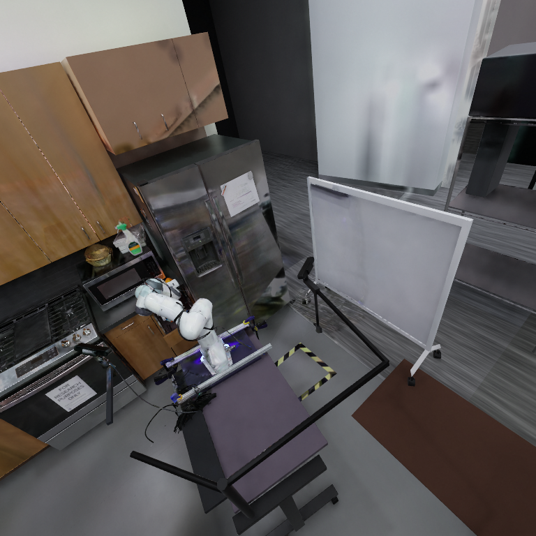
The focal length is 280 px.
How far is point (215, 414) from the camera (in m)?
1.451
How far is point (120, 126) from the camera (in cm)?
172.4
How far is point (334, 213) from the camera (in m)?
2.262
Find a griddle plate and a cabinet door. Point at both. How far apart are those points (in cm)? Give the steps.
Griddle plate: at (33, 338), depth ~ 198.7 cm
Cabinet door: at (105, 209), depth ~ 204.1 cm
Difference in the image plane ~ 106.7 cm
Depth difference = 204.1 - 198.7 = 5.4 cm
Total distance = sqrt(difference in the image plane**2 + depth difference**2) = sqrt(106.7**2 + 5.4**2) = 106.8 cm
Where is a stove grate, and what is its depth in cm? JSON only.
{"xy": [83, 306], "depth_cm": 219.6}
